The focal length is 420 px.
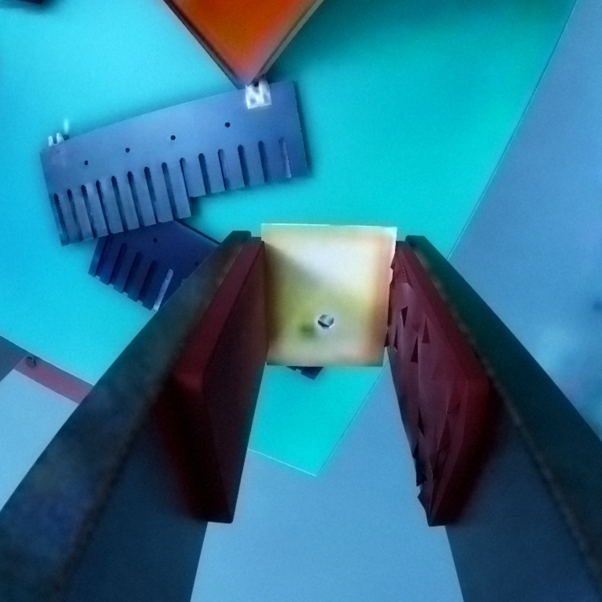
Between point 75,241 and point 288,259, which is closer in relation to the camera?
point 288,259

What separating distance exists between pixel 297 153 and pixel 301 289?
14.4cm

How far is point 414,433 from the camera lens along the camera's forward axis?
0.052 m

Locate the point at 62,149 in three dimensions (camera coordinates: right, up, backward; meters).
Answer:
(-0.137, 0.083, -0.203)

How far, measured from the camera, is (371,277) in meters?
0.072

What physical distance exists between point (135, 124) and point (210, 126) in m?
0.042

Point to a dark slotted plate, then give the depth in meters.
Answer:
(138, 195), 0.211 meters

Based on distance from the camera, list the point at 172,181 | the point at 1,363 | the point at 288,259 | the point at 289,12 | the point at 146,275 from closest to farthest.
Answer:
the point at 288,259
the point at 289,12
the point at 172,181
the point at 146,275
the point at 1,363

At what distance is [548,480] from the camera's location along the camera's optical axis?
0.022m

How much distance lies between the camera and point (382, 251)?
0.230ft

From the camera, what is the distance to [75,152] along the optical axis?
203 millimetres

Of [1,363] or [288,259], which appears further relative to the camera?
[1,363]

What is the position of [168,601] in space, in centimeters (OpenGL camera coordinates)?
(-1.2, -2.6, -2.9)

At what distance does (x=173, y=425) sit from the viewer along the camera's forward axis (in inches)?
1.38

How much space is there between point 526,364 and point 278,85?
191 millimetres

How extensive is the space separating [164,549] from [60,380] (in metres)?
0.977

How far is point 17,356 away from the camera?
0.586 meters

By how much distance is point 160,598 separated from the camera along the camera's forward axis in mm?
28

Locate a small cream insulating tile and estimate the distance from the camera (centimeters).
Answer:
[349, 265], 7.1 centimeters
